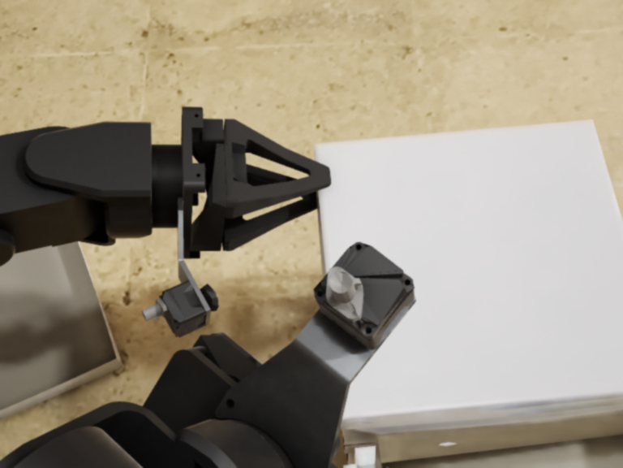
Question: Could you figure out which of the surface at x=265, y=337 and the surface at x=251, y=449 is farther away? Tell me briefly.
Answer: Probably the surface at x=265, y=337.

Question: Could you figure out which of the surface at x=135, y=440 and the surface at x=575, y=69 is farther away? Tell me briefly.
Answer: Probably the surface at x=575, y=69.

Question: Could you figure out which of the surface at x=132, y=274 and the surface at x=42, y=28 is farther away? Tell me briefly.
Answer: Probably the surface at x=42, y=28.

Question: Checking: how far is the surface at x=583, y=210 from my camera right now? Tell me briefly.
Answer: It's 55.2 cm away.

